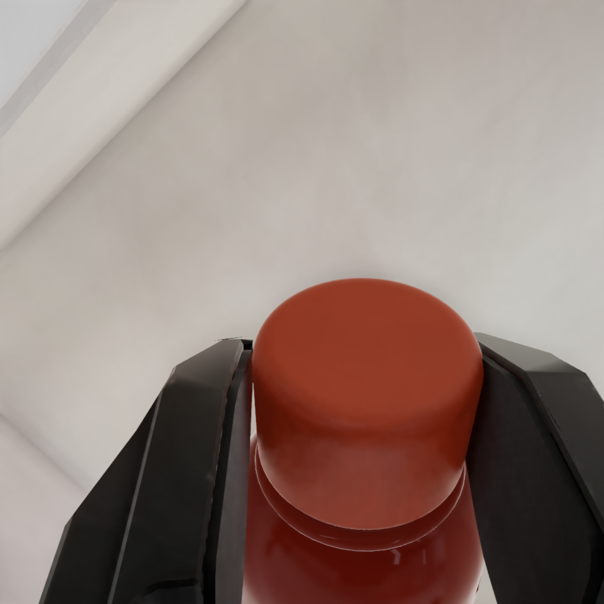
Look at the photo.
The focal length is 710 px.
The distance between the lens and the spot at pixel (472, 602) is 11.2 centimeters.
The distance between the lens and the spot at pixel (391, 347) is 9.1 centimeters.
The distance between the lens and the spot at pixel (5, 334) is 16.5 centimeters.
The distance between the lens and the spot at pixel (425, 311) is 9.7 centimeters.
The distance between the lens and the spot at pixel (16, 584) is 16.3 centimeters.
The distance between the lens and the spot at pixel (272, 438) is 9.1 centimeters.
